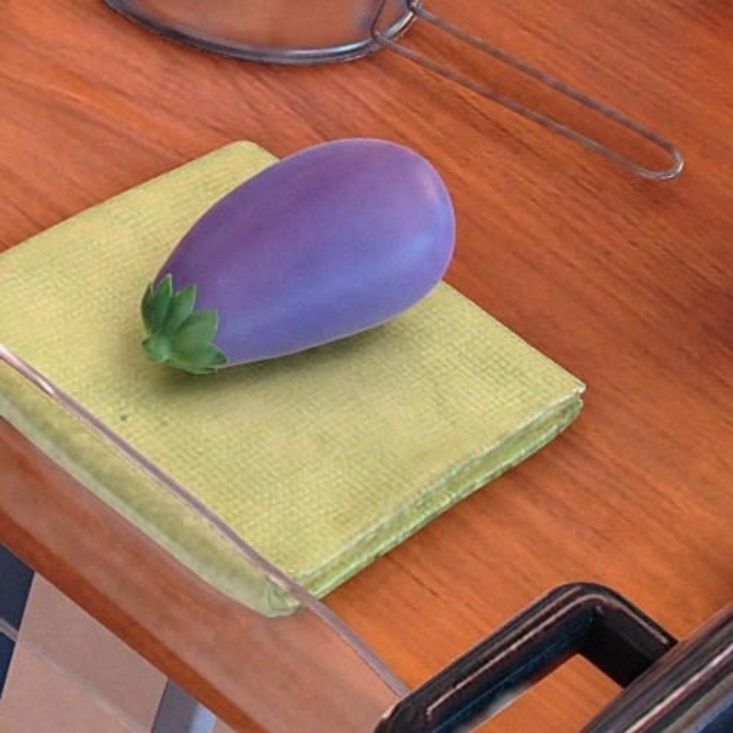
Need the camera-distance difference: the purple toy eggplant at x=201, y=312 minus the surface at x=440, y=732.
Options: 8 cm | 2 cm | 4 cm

8 cm

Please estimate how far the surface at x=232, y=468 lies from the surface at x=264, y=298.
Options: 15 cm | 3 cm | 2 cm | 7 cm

3 cm

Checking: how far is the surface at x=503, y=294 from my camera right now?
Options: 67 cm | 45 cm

67 cm

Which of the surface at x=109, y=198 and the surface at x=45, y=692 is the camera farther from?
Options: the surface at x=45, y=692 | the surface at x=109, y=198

the surface at x=45, y=692

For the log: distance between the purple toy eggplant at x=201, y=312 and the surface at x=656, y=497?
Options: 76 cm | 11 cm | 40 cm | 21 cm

11 cm

